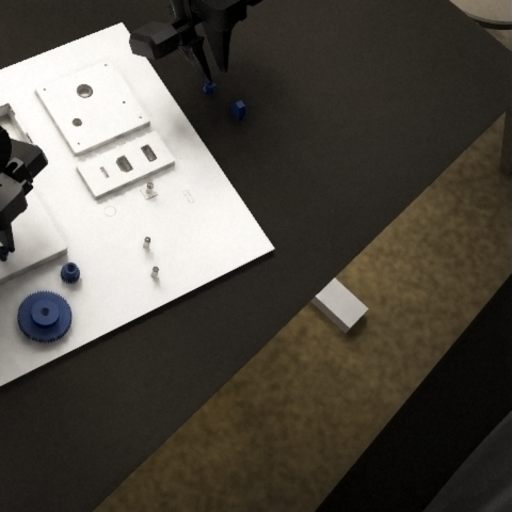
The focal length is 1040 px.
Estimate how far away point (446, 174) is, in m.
2.329
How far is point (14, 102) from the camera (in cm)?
133.7
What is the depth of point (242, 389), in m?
2.040
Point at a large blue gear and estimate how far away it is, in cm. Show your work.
Position in the image: (36, 302)
Edges: (18, 322), (71, 311)
Size in pixels = √((71 - 18)² + (322 - 311)²) = 54 px
True size ≈ 6.2 cm
Depth = focal length · true size / size in pixels = 1040 · 6.2 / 54 = 119.4 cm
